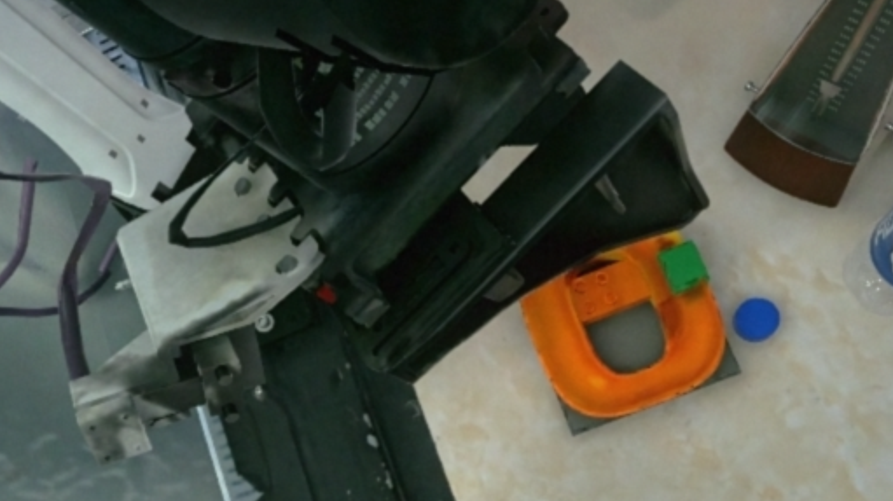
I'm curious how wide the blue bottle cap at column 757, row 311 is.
3 cm
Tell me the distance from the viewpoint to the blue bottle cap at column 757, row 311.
56 cm
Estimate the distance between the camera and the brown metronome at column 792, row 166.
55 cm
